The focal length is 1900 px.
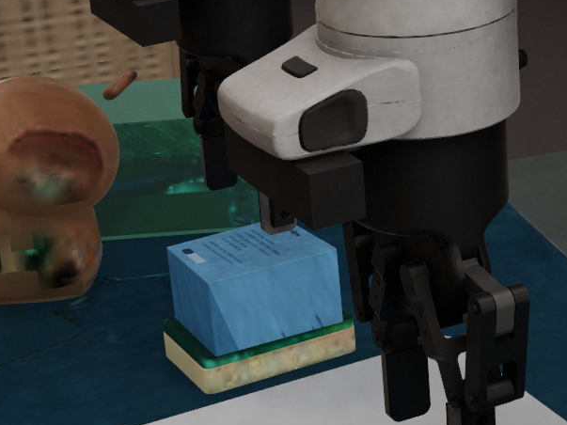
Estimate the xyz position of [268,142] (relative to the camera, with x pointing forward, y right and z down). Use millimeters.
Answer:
(794, -6, -29)

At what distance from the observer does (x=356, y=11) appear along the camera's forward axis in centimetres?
79.9

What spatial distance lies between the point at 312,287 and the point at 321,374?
0.189 feet

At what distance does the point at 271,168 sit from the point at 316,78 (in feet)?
0.151

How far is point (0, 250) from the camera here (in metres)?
1.352

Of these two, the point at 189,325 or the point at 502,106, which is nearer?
the point at 502,106

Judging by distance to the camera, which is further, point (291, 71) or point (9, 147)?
point (9, 147)

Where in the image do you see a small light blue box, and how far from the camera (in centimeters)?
(288,270), 123.0 centimeters

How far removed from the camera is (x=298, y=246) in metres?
1.248

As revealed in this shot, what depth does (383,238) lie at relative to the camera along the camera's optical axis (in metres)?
0.894

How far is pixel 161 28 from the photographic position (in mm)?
1125

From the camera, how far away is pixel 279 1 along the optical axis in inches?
45.95

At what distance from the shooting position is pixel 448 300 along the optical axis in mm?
848

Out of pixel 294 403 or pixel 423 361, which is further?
pixel 294 403

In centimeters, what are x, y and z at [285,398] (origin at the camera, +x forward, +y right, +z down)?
(120.3, 0.1, 11.7)

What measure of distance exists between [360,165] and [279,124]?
0.125ft

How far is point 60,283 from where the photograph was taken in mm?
1368

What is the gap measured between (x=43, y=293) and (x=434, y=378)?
319mm
